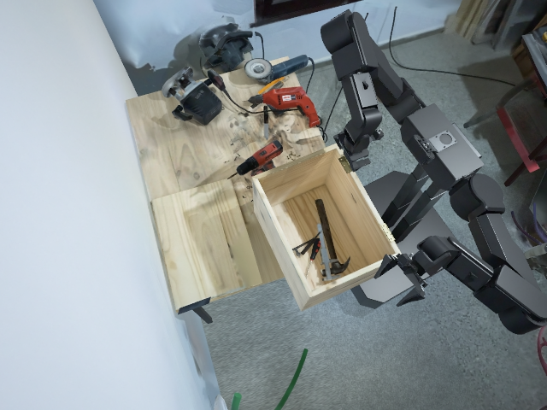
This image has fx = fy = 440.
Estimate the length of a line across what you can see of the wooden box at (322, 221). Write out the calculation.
Real size ≈ 49.2 cm
Opposite edges: (293, 160), (353, 287)
Apparent size = √((353 − 293)² + (287 − 160)²) = 140 px
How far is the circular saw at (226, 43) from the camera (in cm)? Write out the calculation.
Real size ≈ 23.1 cm
Opposite edges: (207, 59), (242, 30)
Apparent size = √((242 − 207)² + (59 − 30)²) = 45 px
Depth = focal length × real size ÷ apparent size = 440 × 23.1 ÷ 45 = 225.9 cm
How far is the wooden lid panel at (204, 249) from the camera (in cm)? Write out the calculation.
Real size ≈ 47.2 cm
Opposite edges: (187, 189), (219, 297)
Apparent size = √((219 − 187)² + (297 − 189)²) = 113 px
Depth = focal length × real size ÷ apparent size = 440 × 47.2 ÷ 113 = 183.8 cm
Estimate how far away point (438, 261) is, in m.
1.188
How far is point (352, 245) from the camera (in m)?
1.789
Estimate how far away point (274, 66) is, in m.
2.054
